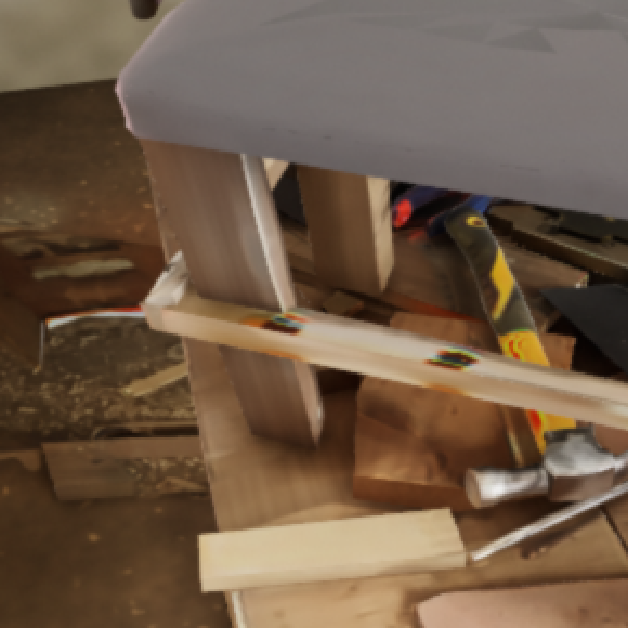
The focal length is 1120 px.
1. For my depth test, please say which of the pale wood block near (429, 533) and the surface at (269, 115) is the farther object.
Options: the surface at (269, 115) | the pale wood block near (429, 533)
the pale wood block near (429, 533)
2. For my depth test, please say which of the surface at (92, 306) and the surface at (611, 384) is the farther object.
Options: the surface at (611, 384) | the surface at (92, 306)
the surface at (92, 306)
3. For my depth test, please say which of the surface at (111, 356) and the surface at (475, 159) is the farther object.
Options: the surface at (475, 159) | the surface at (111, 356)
the surface at (111, 356)
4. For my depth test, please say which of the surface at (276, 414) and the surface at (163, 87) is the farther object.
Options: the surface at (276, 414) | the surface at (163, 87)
the surface at (276, 414)
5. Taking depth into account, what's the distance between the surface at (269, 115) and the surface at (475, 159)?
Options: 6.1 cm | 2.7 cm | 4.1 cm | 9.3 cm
9.3 cm
